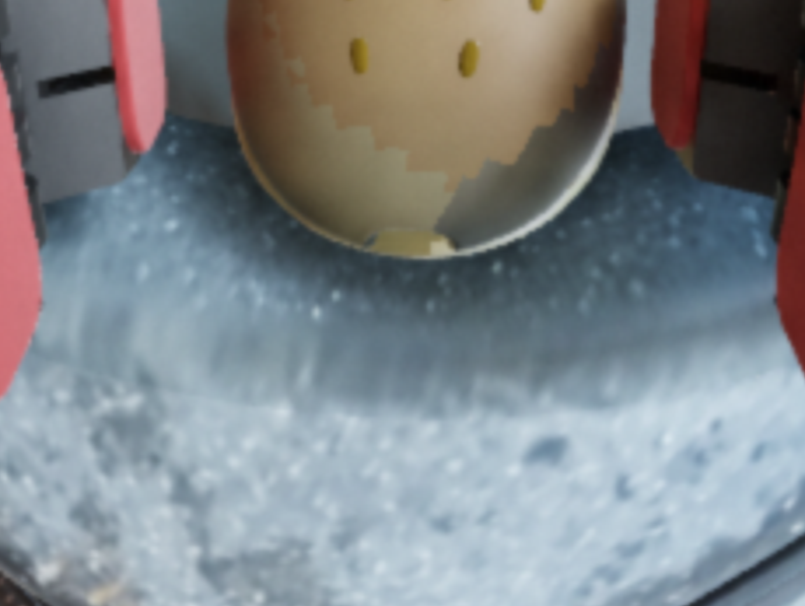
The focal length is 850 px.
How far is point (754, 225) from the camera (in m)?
0.162
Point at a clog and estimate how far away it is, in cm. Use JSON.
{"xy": [355, 40], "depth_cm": 13.8}
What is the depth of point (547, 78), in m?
0.141
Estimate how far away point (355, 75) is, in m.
0.139
